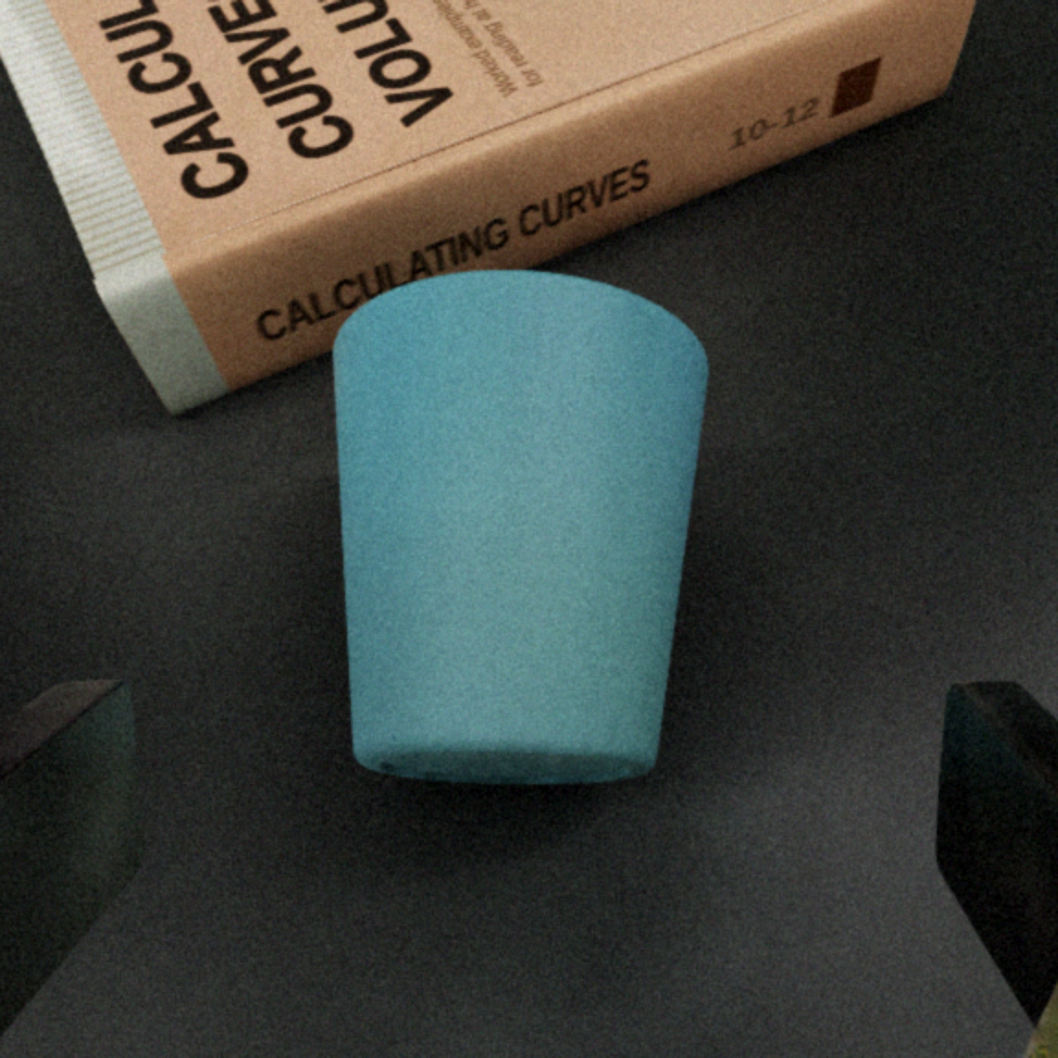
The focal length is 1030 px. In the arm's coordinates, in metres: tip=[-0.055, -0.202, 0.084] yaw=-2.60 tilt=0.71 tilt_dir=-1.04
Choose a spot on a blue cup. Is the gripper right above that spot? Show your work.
Blue cup: pixel (485, 623)
Where the gripper would land: (559, 865)
Gap right in the image: about -0.011 m
Gap up in the image: about 0.028 m
Image right, in the arm's axes = (cos(yaw), sin(yaw)) = (cos(-2.60), sin(-2.60)) = (-0.857, -0.516)
Image up, in the arm's axes = (-sin(yaw), cos(yaw)) = (0.516, -0.857)
Move = gap right * image right + gap up * image up = -0.011 * (-0.857, -0.516) + 0.028 * (0.516, -0.857) = (0.024, -0.018) m
New position = tip + move = (-0.055, -0.202) + (0.024, -0.018) = (-0.031, -0.220) m
Distance to move = sqrt(0.024^2 + (-0.018)^2) = 0.030 m
Lined up (within 0.02 m)? 0.030 >= 0.02, so no
